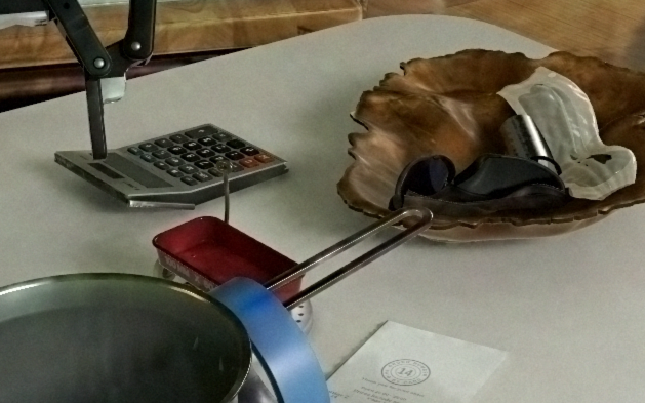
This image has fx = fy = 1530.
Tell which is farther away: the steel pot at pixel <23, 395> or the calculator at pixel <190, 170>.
calculator
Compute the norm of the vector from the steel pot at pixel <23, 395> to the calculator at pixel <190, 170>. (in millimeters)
346
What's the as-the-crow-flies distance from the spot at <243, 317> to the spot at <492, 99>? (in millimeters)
489
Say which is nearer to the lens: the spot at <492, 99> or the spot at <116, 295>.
spot at <116, 295>
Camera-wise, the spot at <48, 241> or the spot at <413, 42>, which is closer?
spot at <48, 241>
